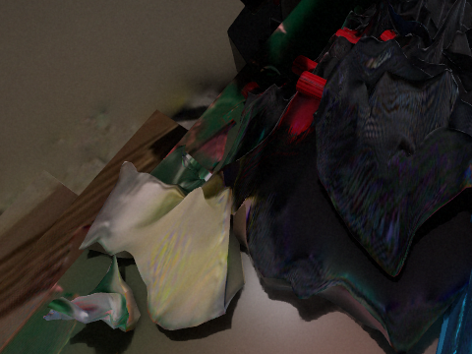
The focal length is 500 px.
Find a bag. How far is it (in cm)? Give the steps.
Pixel: (380, 125)
Opposite edges: (332, 69), (450, 200)
Apparent size = √((450 − 332)² + (200 − 69)²) = 176 px
Actual size ≈ 26.4 cm
Depth = focal length × actual size / apparent size = 500 × 26.4 / 176 = 75.0 cm
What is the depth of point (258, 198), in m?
0.798
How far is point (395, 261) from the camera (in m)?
0.743
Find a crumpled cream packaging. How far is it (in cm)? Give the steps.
Pixel: (157, 220)
Opposite edges: (111, 192), (242, 285)
Apparent size = √((242 − 111)² + (285 − 192)²) = 161 px
Actual size ≈ 30.3 cm
Depth = focal length × actual size / apparent size = 500 × 30.3 / 161 = 94.1 cm
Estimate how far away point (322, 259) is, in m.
0.773
